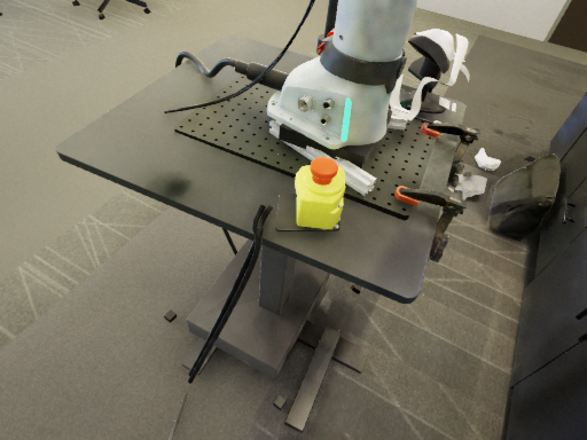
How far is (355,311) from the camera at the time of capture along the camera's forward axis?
1404mm

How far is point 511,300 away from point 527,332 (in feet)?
0.729

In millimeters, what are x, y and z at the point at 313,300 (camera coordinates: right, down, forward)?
(70, 281, 1291)

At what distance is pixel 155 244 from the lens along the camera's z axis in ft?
4.994

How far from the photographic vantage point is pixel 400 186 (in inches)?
24.51

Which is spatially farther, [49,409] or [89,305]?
[89,305]

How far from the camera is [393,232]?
1.924ft

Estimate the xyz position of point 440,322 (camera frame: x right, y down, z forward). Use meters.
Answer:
(0.558, 0.389, 1.405)

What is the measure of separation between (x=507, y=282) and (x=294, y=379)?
0.998 metres

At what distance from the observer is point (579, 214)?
1.338 m

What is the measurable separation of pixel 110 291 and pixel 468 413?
51.05 inches

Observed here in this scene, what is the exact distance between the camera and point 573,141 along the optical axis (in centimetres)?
175.0

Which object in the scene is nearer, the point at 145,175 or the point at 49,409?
the point at 145,175

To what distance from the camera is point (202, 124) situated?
0.713 meters

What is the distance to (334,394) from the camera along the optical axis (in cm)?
119.4

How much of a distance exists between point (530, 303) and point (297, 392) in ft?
3.092

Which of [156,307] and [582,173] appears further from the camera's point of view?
[582,173]
